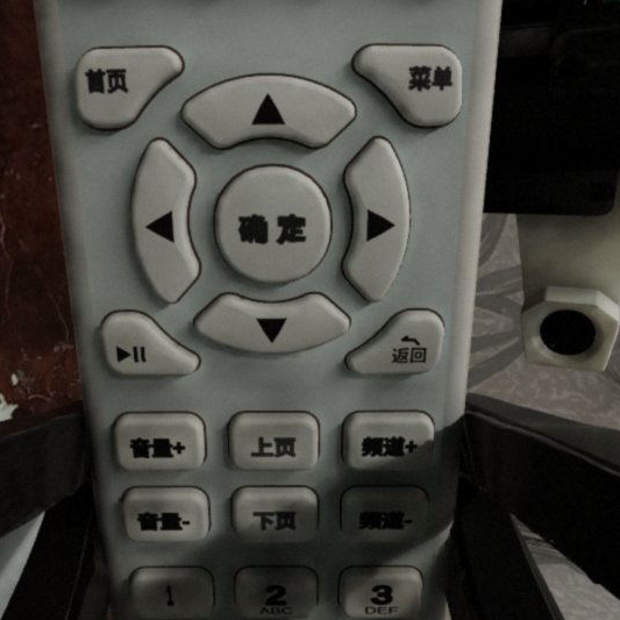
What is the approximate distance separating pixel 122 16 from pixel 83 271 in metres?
0.027

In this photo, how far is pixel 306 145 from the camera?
0.213ft

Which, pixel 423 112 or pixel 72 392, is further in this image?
pixel 72 392

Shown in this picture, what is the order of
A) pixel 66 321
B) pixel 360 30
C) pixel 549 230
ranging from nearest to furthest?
1. pixel 360 30
2. pixel 66 321
3. pixel 549 230

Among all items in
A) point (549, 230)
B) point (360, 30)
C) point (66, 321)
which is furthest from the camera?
point (549, 230)

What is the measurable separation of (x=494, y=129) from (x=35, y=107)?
14.9 centimetres

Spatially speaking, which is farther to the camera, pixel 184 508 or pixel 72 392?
pixel 72 392

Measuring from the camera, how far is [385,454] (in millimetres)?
75

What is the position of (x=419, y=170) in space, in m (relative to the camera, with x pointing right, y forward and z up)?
(0.012, 0.066, 0.015)

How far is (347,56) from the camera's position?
6.3 centimetres

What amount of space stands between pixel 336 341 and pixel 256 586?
3.6 cm

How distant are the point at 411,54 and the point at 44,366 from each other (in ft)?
0.560

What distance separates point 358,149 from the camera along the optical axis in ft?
0.215

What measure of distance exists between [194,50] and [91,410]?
0.142ft

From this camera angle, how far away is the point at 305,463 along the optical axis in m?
0.075

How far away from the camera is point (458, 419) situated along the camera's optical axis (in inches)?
3.00

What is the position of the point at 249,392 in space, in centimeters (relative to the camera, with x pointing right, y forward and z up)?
(-0.7, 7.4, -1.0)

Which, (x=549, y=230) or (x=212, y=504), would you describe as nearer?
(x=212, y=504)

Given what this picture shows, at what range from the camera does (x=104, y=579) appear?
3.16 inches

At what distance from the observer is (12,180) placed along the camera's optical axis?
17.9 cm

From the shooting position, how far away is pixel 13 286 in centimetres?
18.2

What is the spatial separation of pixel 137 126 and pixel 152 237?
12mm

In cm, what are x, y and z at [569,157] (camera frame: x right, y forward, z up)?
(8.5, 20.4, 5.0)
